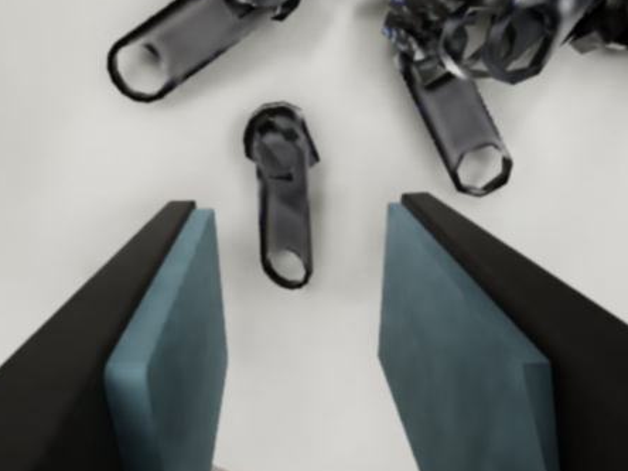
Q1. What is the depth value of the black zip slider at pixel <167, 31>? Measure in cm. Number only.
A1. 6.4

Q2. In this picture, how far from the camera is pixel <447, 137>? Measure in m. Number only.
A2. 0.076

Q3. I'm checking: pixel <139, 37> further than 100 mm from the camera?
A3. No.

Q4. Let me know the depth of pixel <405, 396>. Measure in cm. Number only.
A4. 6.0

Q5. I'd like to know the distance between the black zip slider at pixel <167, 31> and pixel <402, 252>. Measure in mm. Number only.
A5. 48

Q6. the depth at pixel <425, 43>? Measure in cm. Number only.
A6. 6.3

